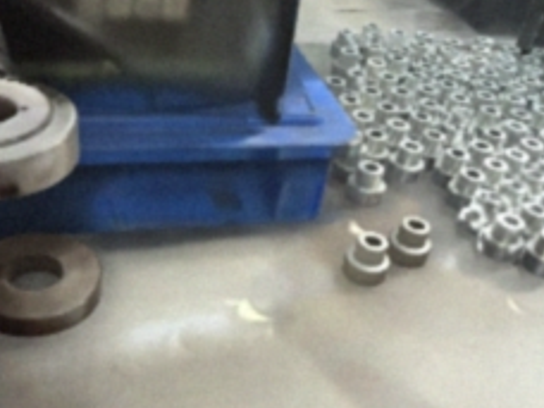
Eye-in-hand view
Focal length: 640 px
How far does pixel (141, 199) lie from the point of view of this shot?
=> Pixel (141, 199) sits about 409 mm away.
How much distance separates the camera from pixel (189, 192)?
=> Close to 417 mm.
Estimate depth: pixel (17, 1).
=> The depth is 353 mm.
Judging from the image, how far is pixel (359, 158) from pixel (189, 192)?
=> About 149 mm apart.
